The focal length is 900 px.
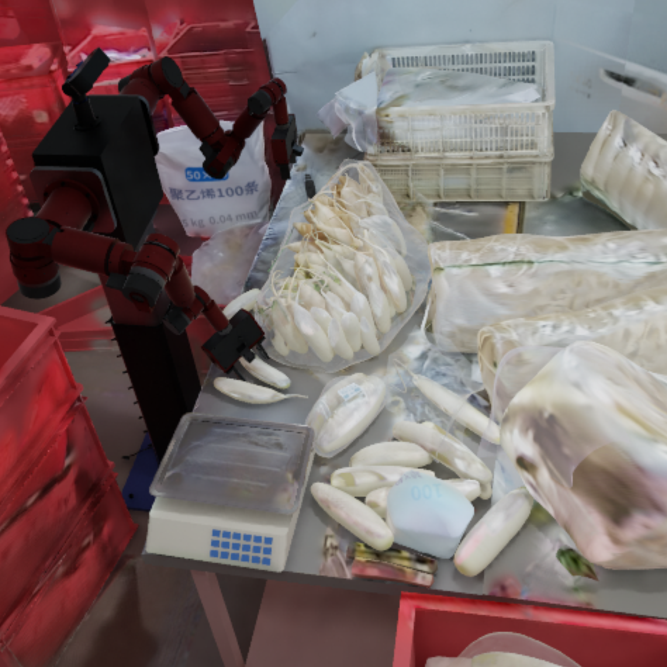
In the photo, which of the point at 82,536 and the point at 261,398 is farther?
the point at 82,536

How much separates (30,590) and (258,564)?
91.3 cm

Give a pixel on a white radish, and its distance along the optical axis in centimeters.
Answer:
[394, 455], 210.8 centimeters

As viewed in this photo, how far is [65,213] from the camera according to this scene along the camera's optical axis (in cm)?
210.2

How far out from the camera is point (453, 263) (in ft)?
7.629

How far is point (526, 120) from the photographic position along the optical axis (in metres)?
2.777

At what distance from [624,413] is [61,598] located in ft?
5.826

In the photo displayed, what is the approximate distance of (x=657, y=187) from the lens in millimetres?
2520

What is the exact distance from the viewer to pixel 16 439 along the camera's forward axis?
236.7 cm

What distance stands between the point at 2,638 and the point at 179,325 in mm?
1040

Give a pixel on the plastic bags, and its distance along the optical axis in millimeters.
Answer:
(450, 82), 2851 millimeters

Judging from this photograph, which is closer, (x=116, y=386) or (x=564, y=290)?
(x=564, y=290)

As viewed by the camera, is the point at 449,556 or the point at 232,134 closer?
the point at 449,556

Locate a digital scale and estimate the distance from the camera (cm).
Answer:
[249,476], 204.6 cm

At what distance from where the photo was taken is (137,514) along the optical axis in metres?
3.103

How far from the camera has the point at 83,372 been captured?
3623mm

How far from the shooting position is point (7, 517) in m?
2.398

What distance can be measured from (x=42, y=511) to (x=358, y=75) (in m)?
1.667

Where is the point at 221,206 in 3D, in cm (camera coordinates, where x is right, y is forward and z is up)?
(-44.3, 353.5, 50.4)

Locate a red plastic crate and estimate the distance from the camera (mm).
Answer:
(21,507), 2449 mm

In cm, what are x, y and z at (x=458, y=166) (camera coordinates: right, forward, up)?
(38.6, 278.8, 51.8)
